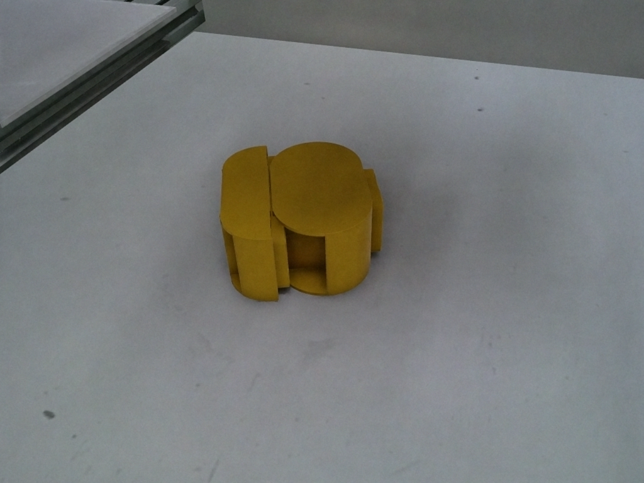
Q1. Camera distance of the oval yellow toy brick at (348,222)?
(A) 51 millimetres
(B) 104 millimetres
(C) 214 millimetres
A1. (C)

Q2. Tell me the distance between the surface at (474,455) and the surface at (367,178).
(A) 113 millimetres
(B) 168 millimetres
(C) 249 millimetres
A2. (A)

Q3. In this image, is the surface at (324,268) over 550 millimetres away from the camera?
(A) Yes
(B) No
A3. (B)

Q4. So how far is the oval yellow toy brick at (348,222) from the surface at (382,67)?
(A) 140 millimetres
(B) 312 millimetres
(C) 94 millimetres
(D) 209 millimetres
A4. (D)

Q5. Depth comparison between the surface at (77,274) and the surface at (474,455): which is farther?
(A) the surface at (77,274)
(B) the surface at (474,455)
A5. (A)

Q6. So how far away from us is the surface at (471,223) in this picture?
(A) 262 millimetres
(B) 535 millimetres
A6. (A)

Q7. Roughly how far is the surface at (471,223) from the surface at (324,268) in the actual scene?
(A) 72 millimetres
(B) 154 millimetres
A7. (A)

Q8. Where along the depth axis is the surface at (51,143), counting from the camera?
(A) 326 millimetres
(B) 648 millimetres
A8. (A)

